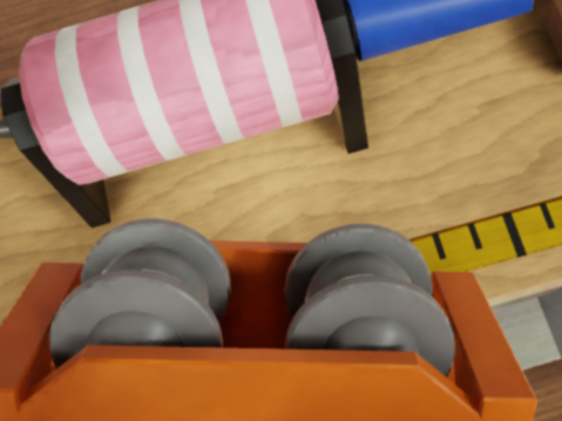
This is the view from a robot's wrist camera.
- Depth reading at the roll at pixel (265, 75)?
- 4.9 inches
- Along the viewing direction, how far away is point (86, 45)?
- 5.0 inches
- Which is the closer of the two, point (471, 372) or point (532, 25)?
- point (471, 372)
- What distance separates point (437, 403) from the camera?
- 2.8 inches
- Guess how far point (361, 324) is from the lens.
- 2.9 inches
